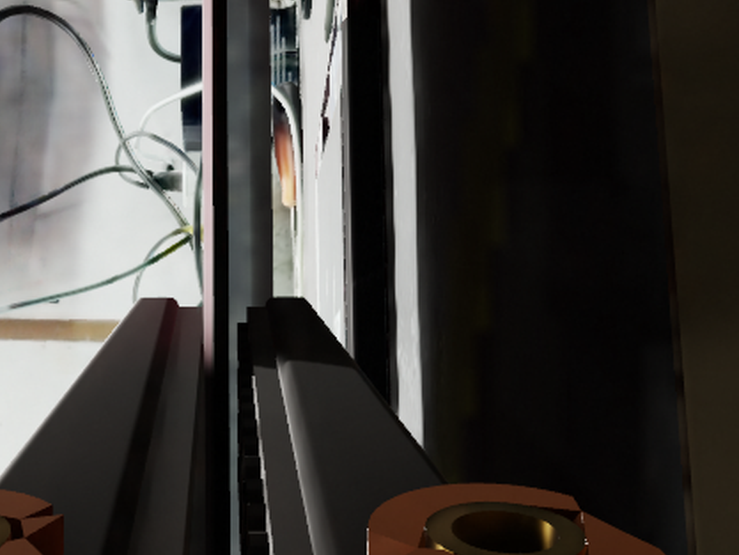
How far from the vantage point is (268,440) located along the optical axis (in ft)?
0.220

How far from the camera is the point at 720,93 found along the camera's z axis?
133 millimetres

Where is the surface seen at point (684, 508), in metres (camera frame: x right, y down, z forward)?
(0.035, 0.026, 0.123)

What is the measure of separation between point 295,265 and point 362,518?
0.772 meters

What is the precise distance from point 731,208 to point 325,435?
0.262ft

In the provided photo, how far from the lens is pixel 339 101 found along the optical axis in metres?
0.386

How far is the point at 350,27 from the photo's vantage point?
0.360 meters

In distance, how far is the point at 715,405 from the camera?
0.124 metres

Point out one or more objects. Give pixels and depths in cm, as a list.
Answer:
- black cable (27, 9): 90.7 cm

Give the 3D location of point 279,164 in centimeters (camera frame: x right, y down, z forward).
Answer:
(-7.1, -8.8, 82.4)

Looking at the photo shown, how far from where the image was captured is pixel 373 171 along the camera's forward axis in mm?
351

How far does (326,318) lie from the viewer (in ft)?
1.442

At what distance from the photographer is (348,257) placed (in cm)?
34.7

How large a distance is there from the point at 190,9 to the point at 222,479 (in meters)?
0.808
